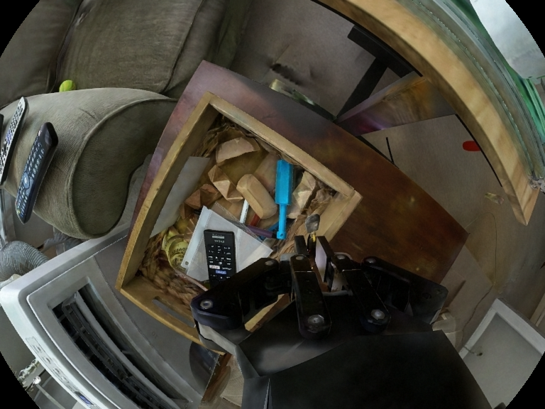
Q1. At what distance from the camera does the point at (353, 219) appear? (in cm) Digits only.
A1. 34.0

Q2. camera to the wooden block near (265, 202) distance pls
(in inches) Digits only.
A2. 11.7

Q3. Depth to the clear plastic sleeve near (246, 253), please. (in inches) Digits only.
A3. 11.8

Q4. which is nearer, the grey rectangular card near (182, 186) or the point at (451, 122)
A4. grey rectangular card near (182, 186)

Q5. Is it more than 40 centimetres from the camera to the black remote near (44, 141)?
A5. no

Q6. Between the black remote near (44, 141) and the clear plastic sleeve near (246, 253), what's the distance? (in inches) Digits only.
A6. 13.4

